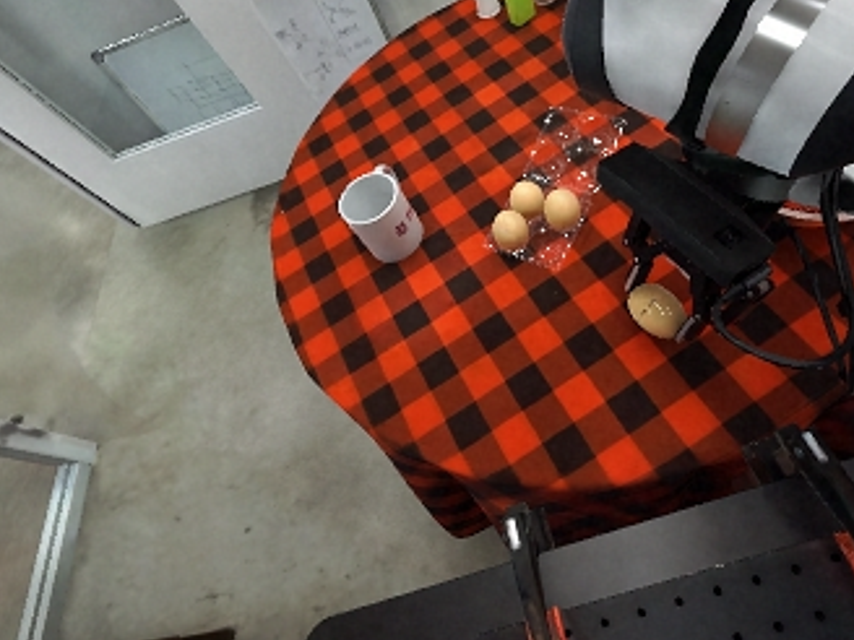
Give me a length estimate for the white mug at [378, 199]. Report lengths in m. About 0.125 metres.
The white mug at [378, 199] or the egg at [667, 321]: which one is nearer the camera? The egg.
Does the white mug at [378, 199] surpass 0.04 metres in width? Yes.
Tell me the distance from the camera to the clear egg carton at [563, 154]. Report lengths in m. About 0.694 metres.
